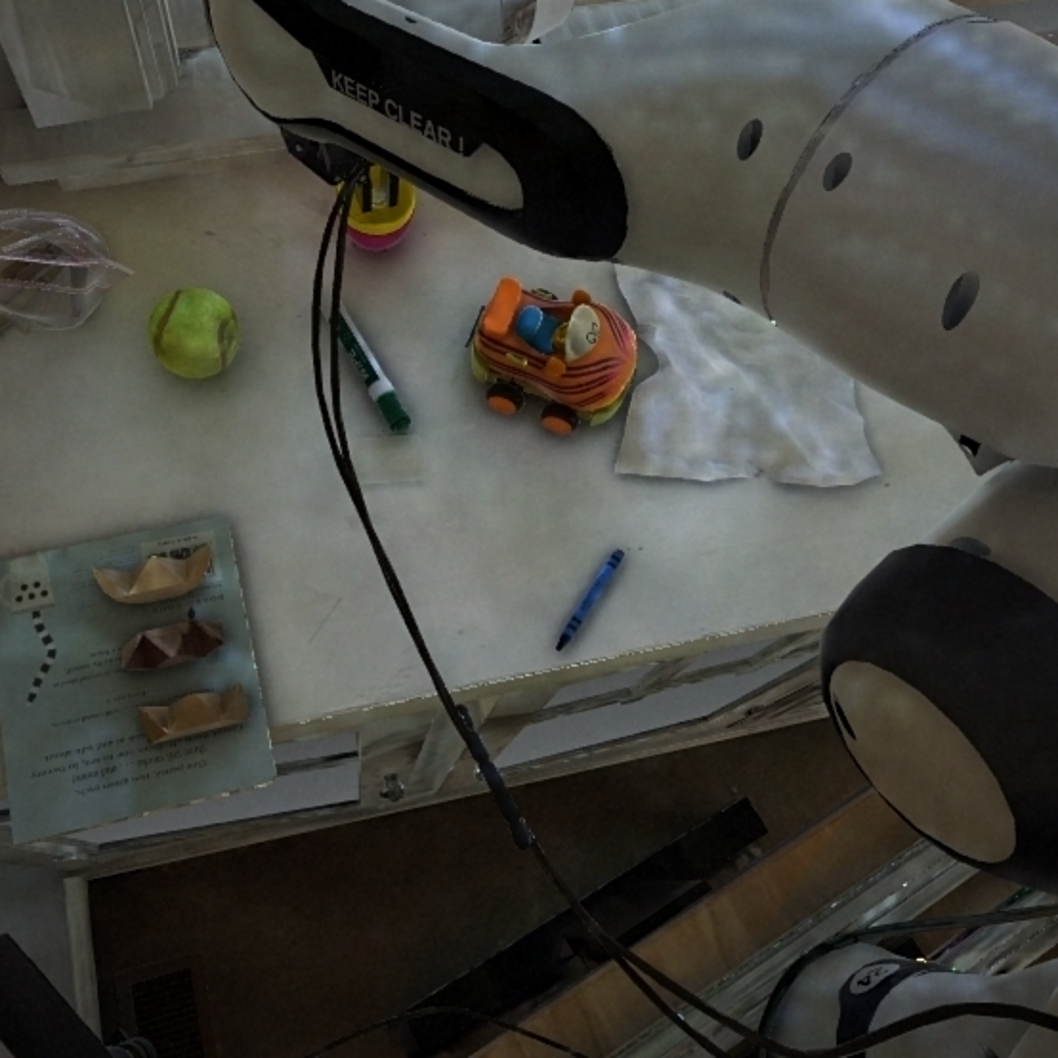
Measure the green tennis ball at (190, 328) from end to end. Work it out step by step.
Actual span: about 6.3 cm
Opposite edges: (160, 299), (227, 365)
Span in pixels = sqrt((227 - 160)^2 + (365 - 299)^2) = 94 px
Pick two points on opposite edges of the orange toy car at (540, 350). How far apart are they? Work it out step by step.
Actual span: about 12.2 cm
Opposite edges: (473, 326), (632, 384)
Span in pixels = sqrt((632 - 473)^2 + (384 - 326)^2) = 169 px
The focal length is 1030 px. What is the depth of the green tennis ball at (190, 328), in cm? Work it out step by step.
Distance from the camera = focal length * actual span / span in pixels = 1030 * 6.3 / 94 = 69.0 cm
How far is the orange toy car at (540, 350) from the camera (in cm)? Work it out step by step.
Distance from the camera = focal length * actual span / span in pixels = 1030 * 12.2 / 169 = 74.4 cm
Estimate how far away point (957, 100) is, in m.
0.28
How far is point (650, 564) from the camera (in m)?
0.73
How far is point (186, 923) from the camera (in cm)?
161.4
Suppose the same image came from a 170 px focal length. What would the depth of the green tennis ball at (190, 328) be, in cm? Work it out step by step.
Distance from the camera = focal length * actual span / span in pixels = 170 * 6.3 / 94 = 11.4 cm
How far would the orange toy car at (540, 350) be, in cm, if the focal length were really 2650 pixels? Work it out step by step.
Distance from the camera = focal length * actual span / span in pixels = 2650 * 12.2 / 169 = 191.3 cm
